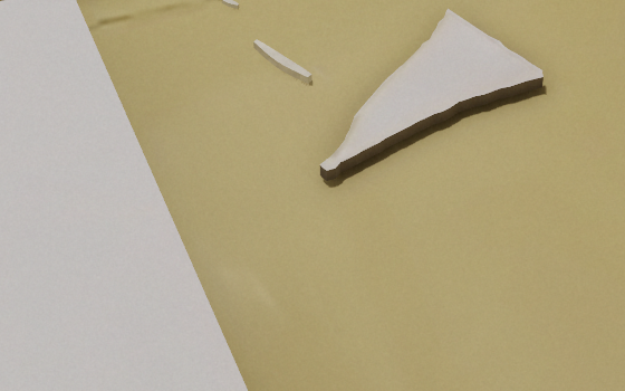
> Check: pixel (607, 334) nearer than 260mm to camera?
nope
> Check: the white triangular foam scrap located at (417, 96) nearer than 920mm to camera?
yep
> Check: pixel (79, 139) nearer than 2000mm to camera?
yep
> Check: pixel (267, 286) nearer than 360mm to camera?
nope
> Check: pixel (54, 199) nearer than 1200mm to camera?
yep
